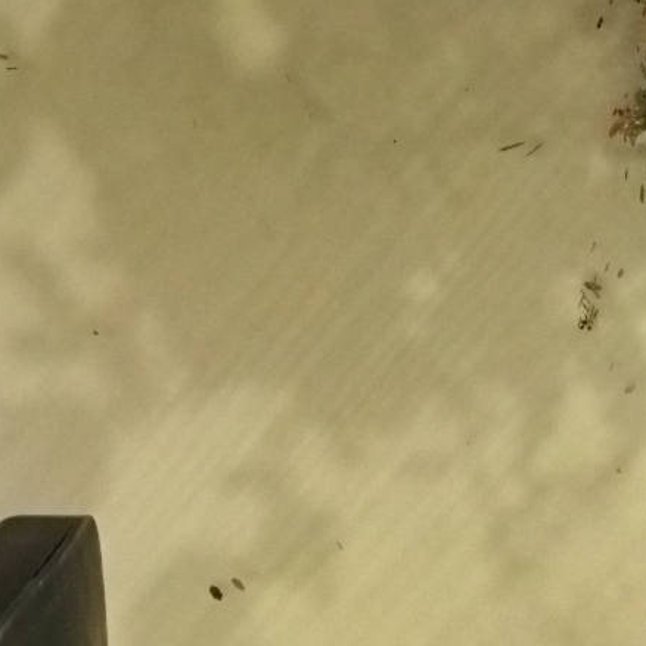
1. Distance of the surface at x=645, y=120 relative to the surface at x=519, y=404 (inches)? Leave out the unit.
3.4
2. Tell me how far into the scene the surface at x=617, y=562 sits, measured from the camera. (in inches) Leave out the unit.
15.8
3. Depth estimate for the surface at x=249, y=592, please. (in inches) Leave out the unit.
16.1
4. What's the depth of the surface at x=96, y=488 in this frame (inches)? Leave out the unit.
16.2
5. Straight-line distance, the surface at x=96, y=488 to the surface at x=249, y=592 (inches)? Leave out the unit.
2.1
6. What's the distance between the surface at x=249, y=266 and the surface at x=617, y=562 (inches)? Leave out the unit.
5.3
